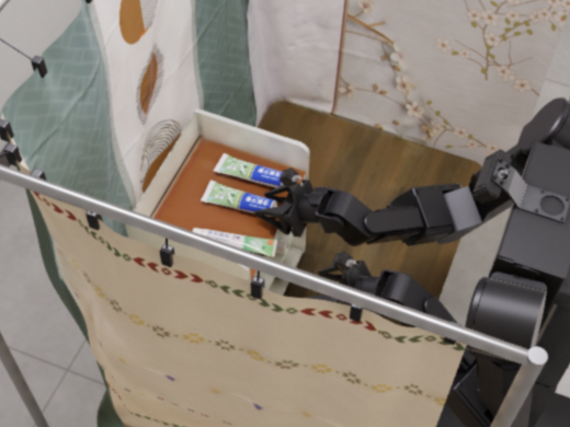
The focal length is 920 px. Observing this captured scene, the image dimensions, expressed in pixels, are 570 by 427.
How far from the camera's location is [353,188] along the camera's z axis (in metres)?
2.341

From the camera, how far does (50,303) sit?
2.984 metres

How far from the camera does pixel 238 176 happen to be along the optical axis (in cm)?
193.6

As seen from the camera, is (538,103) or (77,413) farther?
(538,103)

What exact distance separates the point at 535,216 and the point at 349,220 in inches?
15.47

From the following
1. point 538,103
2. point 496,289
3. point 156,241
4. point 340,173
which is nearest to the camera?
point 496,289

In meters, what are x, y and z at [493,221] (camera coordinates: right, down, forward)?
(0.728, 0.029, 3.192)

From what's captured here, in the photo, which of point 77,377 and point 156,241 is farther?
point 77,377

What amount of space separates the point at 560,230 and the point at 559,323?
0.774 ft

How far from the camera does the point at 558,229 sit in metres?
1.478

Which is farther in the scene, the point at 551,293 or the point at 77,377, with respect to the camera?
the point at 77,377

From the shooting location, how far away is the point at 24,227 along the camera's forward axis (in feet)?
10.355

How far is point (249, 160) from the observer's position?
6.493ft

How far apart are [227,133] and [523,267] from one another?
30.29 inches

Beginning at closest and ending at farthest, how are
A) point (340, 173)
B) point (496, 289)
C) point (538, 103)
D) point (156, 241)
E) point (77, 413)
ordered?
point (496, 289)
point (156, 241)
point (340, 173)
point (77, 413)
point (538, 103)

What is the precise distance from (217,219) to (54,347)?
4.037 ft

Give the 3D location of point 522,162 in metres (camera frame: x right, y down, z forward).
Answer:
(0.438, -0.094, 1.693)

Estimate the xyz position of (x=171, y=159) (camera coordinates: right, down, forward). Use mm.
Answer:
(-233, -111, 1905)

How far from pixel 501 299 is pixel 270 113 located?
3.970 feet

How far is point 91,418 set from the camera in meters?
2.757

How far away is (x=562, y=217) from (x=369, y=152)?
96.7cm

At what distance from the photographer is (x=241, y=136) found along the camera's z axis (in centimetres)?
195.6

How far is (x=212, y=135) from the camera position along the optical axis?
6.545 feet
